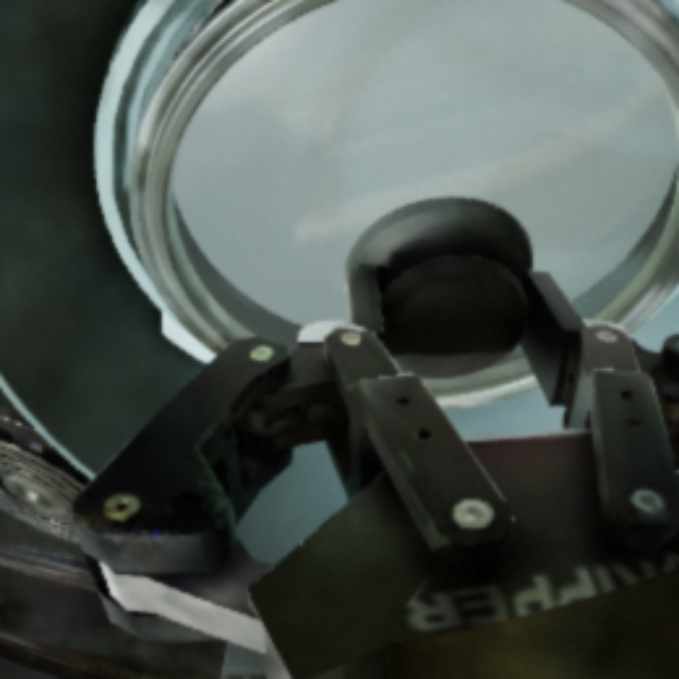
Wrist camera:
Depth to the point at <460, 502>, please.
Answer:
80 mm.
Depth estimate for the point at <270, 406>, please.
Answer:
122 mm.
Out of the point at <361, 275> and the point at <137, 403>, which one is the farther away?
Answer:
The point at <137, 403>.
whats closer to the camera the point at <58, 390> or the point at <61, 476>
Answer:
The point at <58, 390>.
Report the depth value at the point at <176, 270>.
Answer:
194 mm.
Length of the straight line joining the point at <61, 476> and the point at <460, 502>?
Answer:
364 mm.
